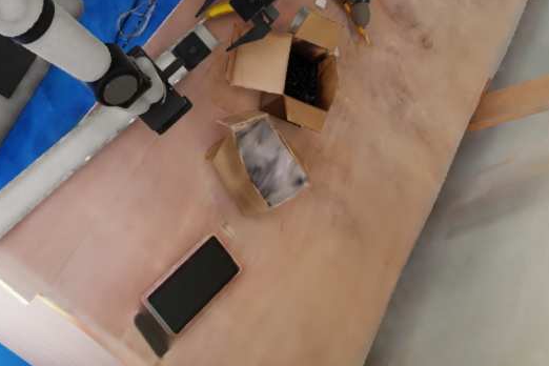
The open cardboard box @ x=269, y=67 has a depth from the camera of 5 ft.
